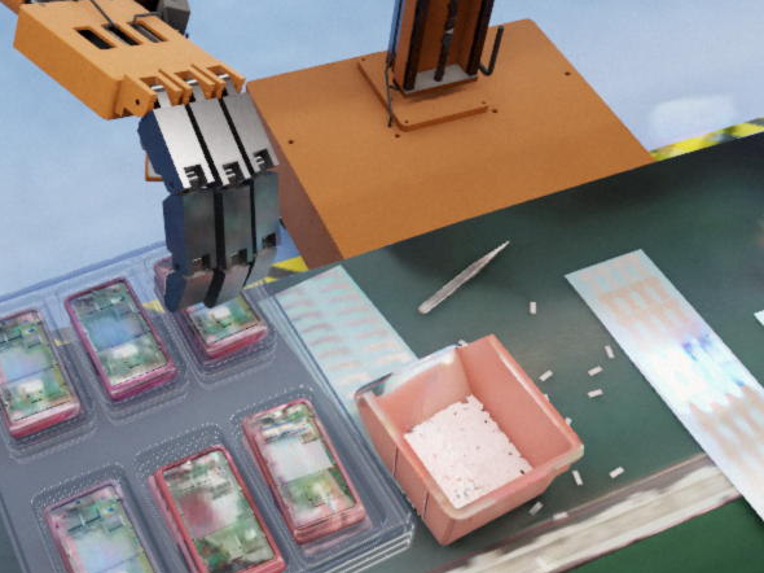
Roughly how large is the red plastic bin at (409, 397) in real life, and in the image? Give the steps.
Actual span ~ 15.5 cm
Edge pixels: (429, 355), (512, 509)
Span in pixels = sqrt((512 - 429)**2 + (509 - 355)**2) = 175 px
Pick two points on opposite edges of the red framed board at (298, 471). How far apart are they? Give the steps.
Actual span ~ 6.4 cm
Edge pixels: (268, 487), (336, 453)
Span in pixels = sqrt((336 - 268)**2 + (487 - 453)**2) = 76 px
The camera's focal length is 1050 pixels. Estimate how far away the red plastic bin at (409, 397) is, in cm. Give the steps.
Distance = focal length * actual span / span in pixels = 1050 * 15.5 / 175 = 93.0 cm
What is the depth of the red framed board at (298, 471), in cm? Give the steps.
Distance = focal length * actual span / span in pixels = 1050 * 6.4 / 76 = 88.4 cm
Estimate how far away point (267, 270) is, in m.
0.88
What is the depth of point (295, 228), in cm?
176.2
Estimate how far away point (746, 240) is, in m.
1.11
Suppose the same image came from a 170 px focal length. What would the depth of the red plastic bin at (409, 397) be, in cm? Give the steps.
Distance = focal length * actual span / span in pixels = 170 * 15.5 / 175 = 15.1 cm
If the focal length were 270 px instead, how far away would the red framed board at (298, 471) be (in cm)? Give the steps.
Distance = focal length * actual span / span in pixels = 270 * 6.4 / 76 = 22.7 cm
